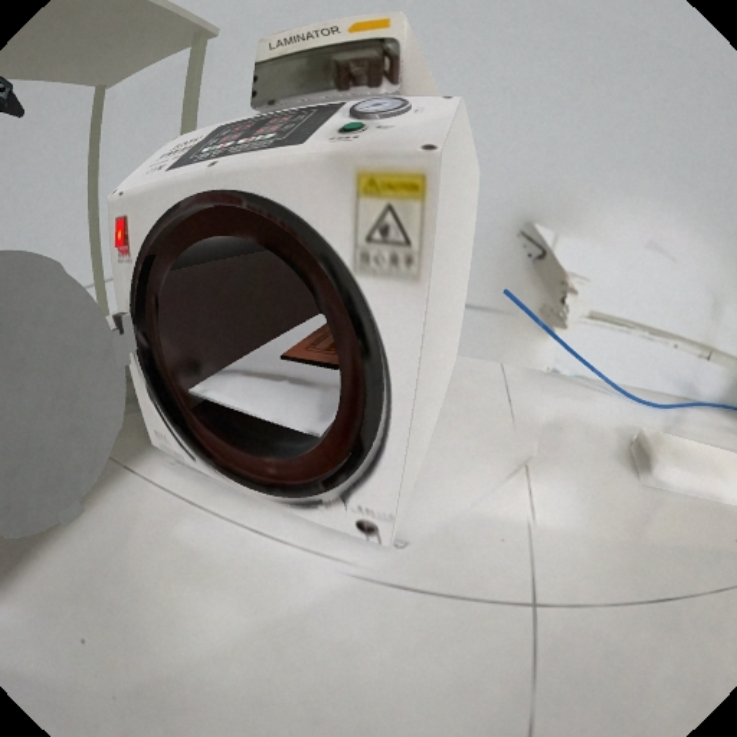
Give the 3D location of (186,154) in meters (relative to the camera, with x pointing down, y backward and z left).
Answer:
(-0.173, -0.205, 0.148)

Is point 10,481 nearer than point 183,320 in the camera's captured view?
Yes

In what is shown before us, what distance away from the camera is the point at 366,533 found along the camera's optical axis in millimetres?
254

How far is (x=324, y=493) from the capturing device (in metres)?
0.250

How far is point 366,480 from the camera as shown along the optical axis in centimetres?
22.8

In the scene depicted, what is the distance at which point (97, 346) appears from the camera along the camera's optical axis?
215 mm

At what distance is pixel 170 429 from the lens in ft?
0.994

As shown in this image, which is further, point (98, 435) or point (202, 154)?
point (98, 435)

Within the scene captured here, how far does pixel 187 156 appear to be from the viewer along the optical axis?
202 mm

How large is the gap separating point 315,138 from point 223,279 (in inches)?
7.95

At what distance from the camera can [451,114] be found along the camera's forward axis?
156mm

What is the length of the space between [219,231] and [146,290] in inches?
4.38

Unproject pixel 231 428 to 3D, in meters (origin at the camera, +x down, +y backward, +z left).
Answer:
(0.058, -0.301, 0.132)

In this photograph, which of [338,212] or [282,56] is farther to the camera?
[282,56]

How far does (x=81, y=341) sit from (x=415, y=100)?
31.0 cm

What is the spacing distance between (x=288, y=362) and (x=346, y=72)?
0.286 meters

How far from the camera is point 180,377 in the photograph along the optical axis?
0.288m
